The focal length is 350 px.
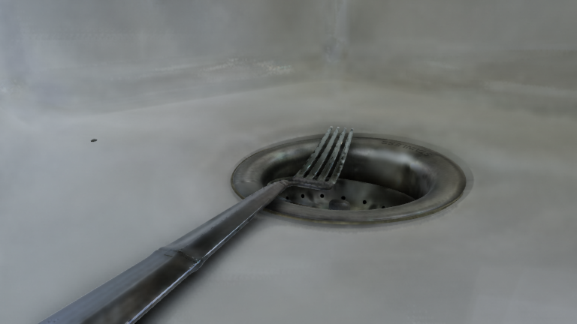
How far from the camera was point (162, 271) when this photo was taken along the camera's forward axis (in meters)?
0.093

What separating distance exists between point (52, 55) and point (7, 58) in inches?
1.22

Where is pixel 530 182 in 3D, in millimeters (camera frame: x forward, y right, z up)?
(137, 96, -8)

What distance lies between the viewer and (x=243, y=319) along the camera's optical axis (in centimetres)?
8.1

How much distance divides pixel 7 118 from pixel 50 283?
0.715 feet

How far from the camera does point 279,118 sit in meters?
0.257

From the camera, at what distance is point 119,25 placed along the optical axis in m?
0.321

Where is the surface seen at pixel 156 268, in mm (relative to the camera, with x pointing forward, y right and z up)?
(94, -36, -29)

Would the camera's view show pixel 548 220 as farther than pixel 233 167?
No

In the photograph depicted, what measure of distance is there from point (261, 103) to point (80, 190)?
0.173m

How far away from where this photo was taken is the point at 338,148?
0.216 metres

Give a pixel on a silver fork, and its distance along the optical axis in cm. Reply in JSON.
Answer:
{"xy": [96, 304], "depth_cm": 8.1}

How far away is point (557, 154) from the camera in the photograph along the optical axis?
0.526ft

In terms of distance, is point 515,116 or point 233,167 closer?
point 233,167

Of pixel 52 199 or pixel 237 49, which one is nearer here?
pixel 52 199

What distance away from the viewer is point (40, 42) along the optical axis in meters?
0.295

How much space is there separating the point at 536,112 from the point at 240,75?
266 mm

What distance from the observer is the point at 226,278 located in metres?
0.096
